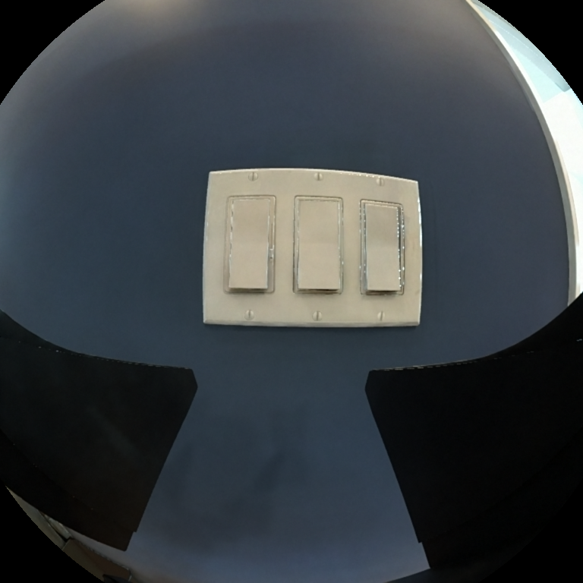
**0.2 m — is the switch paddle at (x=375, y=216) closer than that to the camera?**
Yes

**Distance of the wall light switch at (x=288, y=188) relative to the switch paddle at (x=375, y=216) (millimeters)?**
About 63 mm

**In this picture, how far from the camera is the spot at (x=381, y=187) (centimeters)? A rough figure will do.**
About 15 cm

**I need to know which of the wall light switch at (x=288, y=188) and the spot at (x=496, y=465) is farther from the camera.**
The wall light switch at (x=288, y=188)

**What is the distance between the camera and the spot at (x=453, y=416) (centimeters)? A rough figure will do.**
About 4 cm

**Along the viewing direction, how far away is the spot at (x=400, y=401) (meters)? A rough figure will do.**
About 0.06 m

